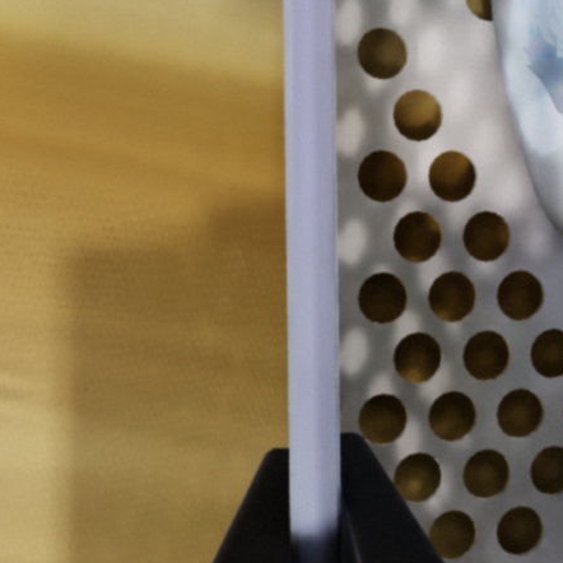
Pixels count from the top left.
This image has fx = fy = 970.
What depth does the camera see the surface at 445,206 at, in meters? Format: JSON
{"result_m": 0.185}
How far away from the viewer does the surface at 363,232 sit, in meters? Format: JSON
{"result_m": 0.183}
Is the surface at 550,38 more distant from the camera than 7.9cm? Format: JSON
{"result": true}
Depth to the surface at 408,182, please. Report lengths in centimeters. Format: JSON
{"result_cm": 18.4}
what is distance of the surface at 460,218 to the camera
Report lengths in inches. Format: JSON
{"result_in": 7.3}
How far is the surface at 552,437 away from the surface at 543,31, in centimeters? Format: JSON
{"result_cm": 7.9}
